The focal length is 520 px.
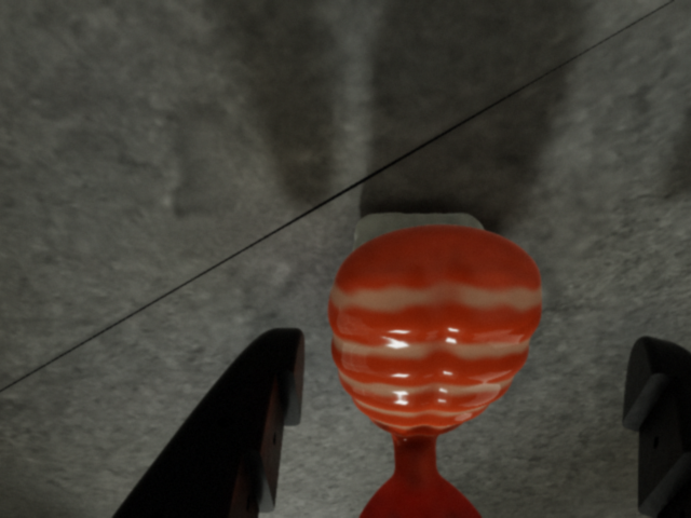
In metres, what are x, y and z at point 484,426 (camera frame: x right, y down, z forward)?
(0.029, 0.035, 0.108)

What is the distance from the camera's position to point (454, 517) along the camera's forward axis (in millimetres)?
69

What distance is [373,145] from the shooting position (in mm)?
63

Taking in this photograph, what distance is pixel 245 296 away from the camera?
8.2cm

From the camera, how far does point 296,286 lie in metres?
0.08

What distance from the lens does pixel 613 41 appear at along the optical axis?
0.06 metres

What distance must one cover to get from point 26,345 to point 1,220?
0.03 metres

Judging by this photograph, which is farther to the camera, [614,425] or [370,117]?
[614,425]

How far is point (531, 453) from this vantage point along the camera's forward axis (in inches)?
4.58

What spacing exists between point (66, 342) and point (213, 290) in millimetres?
30

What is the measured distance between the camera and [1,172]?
0.07 meters

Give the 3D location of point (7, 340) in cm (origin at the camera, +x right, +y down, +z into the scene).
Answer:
(-5.7, 1.4, 8.9)

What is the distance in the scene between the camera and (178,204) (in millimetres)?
70

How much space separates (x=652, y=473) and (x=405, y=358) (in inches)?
1.22

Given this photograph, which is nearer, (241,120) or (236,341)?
(241,120)

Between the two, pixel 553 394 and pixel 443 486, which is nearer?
pixel 443 486
